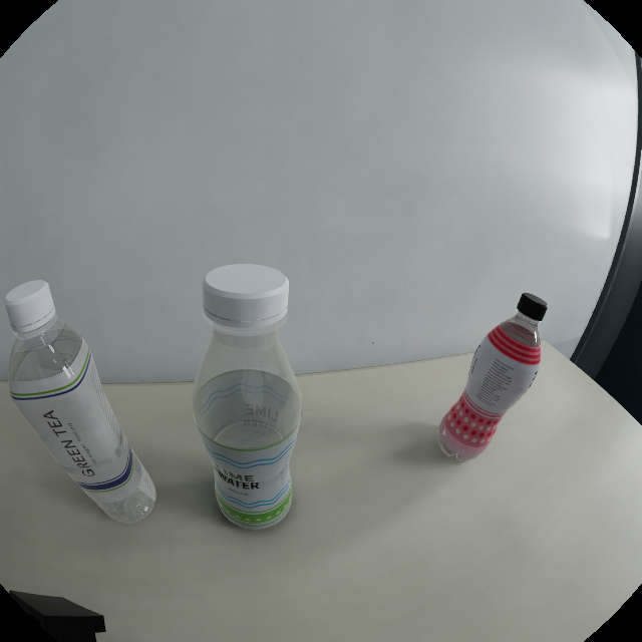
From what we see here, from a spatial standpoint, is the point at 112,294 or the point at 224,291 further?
the point at 112,294

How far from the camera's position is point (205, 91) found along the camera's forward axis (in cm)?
20.4

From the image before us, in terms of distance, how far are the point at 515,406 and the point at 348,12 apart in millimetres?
618

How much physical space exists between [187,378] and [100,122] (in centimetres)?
34.1

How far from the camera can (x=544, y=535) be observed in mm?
191

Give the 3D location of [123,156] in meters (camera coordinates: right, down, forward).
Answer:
(-0.201, -0.168, 0.209)

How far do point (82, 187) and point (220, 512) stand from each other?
1.182ft

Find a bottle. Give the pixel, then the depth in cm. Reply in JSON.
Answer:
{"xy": [240, 437], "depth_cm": 13.7}

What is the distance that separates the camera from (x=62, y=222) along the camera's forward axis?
21.2 centimetres

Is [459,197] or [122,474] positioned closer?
[122,474]

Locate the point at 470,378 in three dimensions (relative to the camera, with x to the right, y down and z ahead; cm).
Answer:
(15.9, 6.1, 27.1)

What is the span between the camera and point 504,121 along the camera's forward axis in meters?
0.30

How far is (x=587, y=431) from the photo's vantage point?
33.6cm

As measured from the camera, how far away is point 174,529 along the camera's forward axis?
0.19 m

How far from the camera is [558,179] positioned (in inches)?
15.28

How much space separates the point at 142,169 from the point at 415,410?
0.45 meters

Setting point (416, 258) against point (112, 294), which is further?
point (416, 258)

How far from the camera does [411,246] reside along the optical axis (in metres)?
0.37
